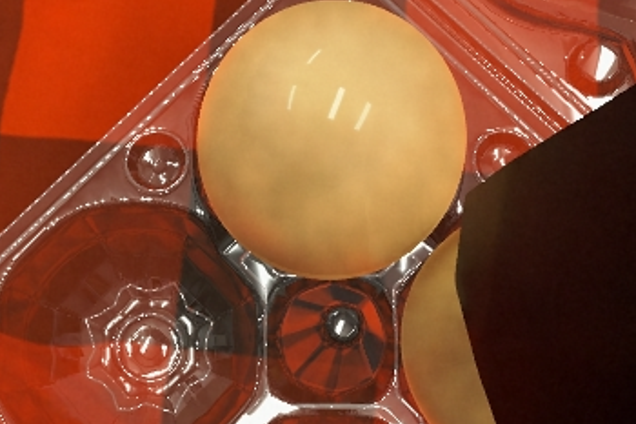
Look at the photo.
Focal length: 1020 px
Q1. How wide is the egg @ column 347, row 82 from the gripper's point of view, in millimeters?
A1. 42 mm

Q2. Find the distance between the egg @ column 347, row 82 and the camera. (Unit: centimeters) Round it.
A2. 14 cm

